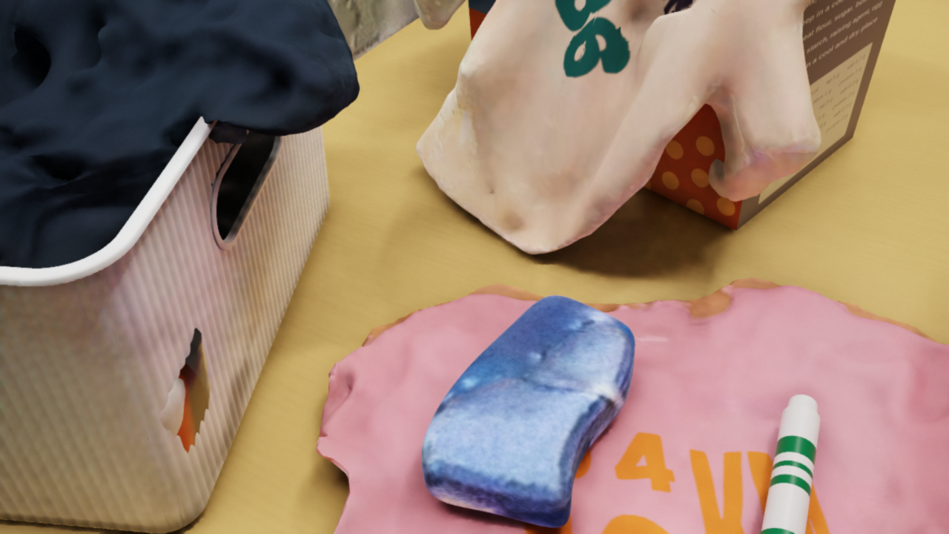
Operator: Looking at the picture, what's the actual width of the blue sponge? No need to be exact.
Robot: 7 cm
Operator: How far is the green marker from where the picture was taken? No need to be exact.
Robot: 37 cm
